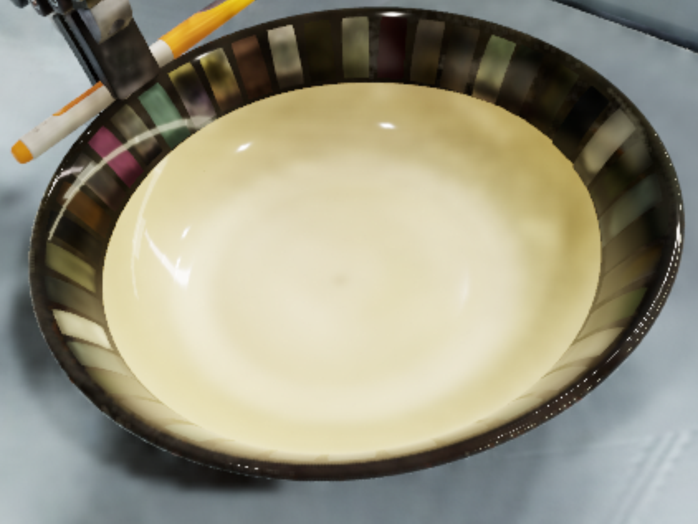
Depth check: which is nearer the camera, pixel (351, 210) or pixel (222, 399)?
Pixel (222, 399)
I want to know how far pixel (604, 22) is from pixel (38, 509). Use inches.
About 12.8 inches
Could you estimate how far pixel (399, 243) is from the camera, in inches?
About 12.1 inches
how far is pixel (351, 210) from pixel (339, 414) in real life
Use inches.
About 3.5 inches
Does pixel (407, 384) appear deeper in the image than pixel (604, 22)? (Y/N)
N
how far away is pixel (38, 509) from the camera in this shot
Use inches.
About 10.3 inches
